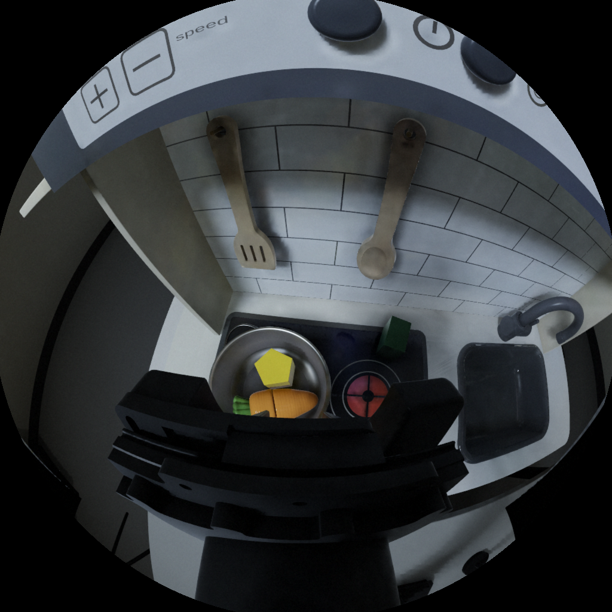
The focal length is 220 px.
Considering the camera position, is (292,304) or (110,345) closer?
(292,304)

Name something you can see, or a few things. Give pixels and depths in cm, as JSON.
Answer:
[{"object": "wooden slotted spatula", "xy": [229, 158], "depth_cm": 11.5}, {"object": "tap spout", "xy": [532, 316], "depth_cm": 19.0}, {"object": "green block", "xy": [392, 349], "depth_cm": 22.4}, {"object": "wooden spoon", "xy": [402, 168], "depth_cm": 10.5}, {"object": "yellow block", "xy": [268, 367], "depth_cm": 21.0}]

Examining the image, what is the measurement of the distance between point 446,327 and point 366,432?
305 millimetres

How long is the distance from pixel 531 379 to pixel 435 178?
1.398 feet

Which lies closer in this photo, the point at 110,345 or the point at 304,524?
the point at 304,524

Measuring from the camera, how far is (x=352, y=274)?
24.5cm

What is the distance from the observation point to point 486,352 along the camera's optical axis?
0.836ft

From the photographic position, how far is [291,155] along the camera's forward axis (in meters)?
0.130

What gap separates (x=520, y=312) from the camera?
222mm

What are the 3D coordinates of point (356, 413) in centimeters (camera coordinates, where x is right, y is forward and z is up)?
(5.8, 22.2, -12.3)

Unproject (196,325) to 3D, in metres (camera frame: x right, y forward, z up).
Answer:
(-0.158, 0.286, -0.028)

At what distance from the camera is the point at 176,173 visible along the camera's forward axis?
0.465ft

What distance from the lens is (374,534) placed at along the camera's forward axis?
1.00 inches

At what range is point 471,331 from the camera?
0.869 ft

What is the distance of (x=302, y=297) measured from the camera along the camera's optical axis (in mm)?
302

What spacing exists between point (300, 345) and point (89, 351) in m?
1.451

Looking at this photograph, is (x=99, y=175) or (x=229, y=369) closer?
(x=99, y=175)

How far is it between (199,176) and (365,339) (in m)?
0.256
